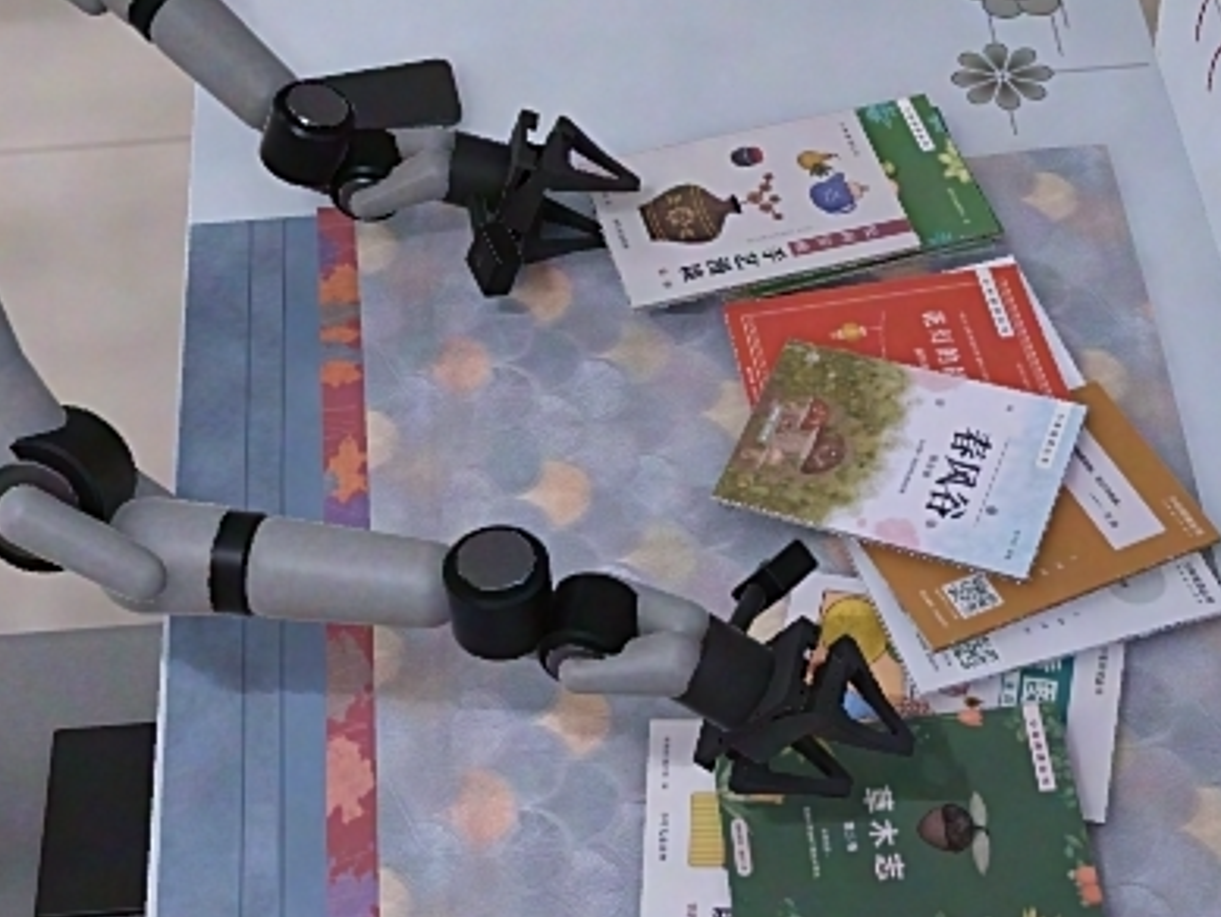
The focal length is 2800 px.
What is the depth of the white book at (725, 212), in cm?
222.6
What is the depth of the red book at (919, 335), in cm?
209.5
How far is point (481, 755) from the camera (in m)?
1.848
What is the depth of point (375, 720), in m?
1.873
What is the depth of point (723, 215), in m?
2.177
